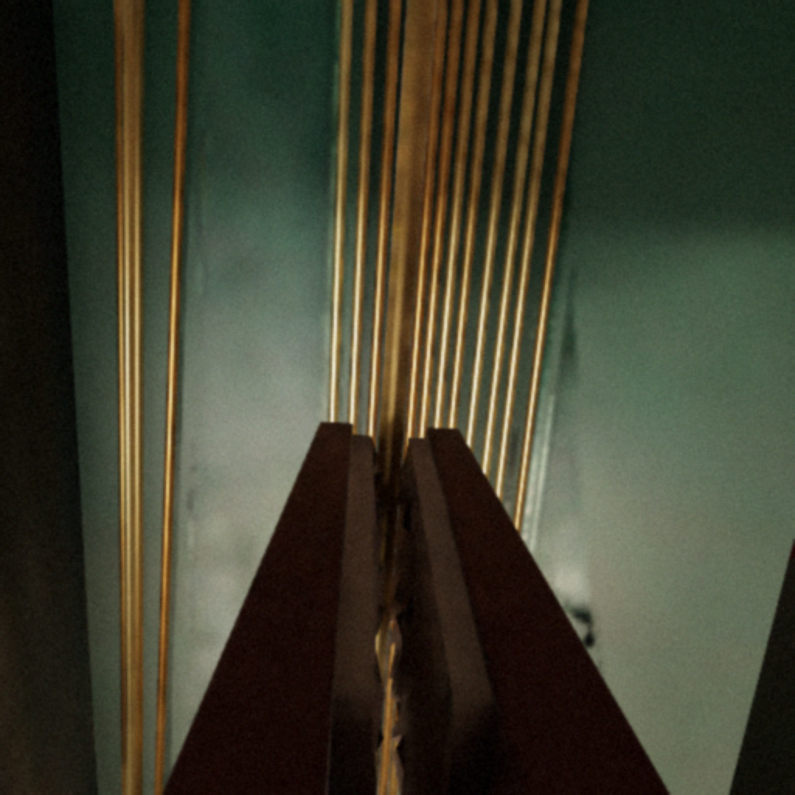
Figure out the distance from the fingertips to the long brass rod @ (x=128, y=11). Give it in centimeters. Use a full sentence.

The distance separating the long brass rod @ (x=128, y=11) from the fingertips is 12.1 cm.

From the tips of the fingers, how far forward along the approach axis is the brass rod @ (x=513, y=364)? Give it in centimeters. Use a full sentence.

In the pointing direction, the distance still to close between the jaws and the brass rod @ (x=513, y=364) is 8.6 cm.

Tell me if the tool tip is pointed at the brass rod @ (x=513, y=364) with no more than 2.3 cm of miss.

No

